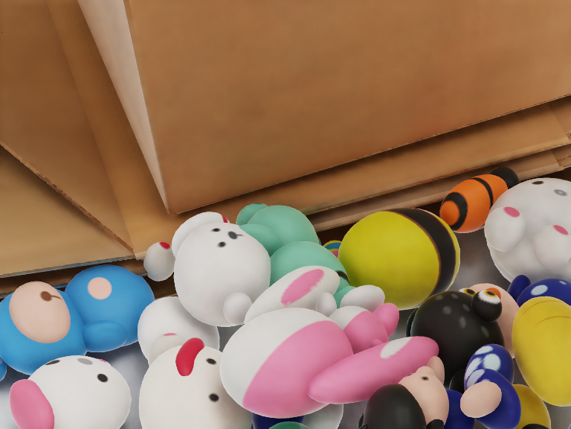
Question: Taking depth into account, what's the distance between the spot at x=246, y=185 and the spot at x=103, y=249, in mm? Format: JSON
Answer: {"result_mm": 52}

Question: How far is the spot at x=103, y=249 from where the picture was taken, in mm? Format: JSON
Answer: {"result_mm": 714}

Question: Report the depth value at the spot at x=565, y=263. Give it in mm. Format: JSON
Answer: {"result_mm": 684}

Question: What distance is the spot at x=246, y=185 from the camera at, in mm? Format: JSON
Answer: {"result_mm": 720}

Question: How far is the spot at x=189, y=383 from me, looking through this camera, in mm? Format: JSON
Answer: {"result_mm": 654}

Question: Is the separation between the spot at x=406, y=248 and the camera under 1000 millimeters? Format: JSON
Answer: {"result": true}

